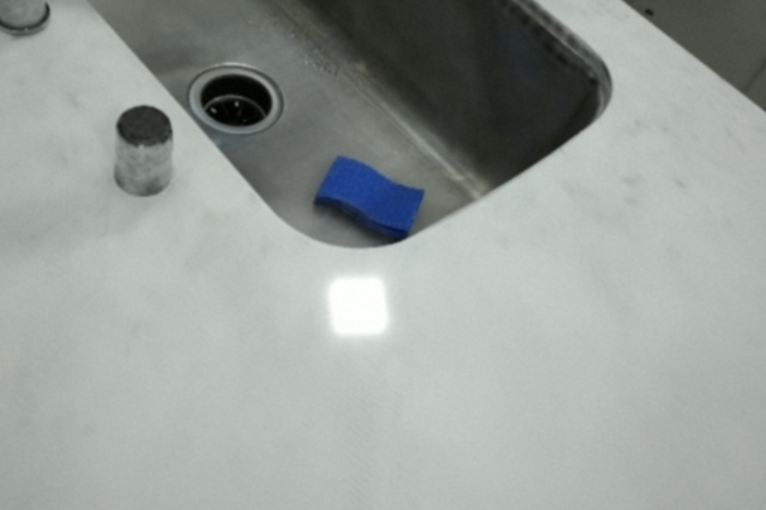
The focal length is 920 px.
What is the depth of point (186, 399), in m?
0.622
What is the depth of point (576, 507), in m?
0.626
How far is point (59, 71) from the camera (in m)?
0.790
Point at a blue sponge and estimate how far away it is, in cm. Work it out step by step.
Pixel: (372, 210)
Endpoints: (325, 177), (415, 217)
Apparent size = √((415 - 325)² + (217 - 177)²) = 98 px
Real size ≈ 11.2 cm
Depth = focal length × real size / apparent size = 920 × 11.2 / 98 = 105.1 cm
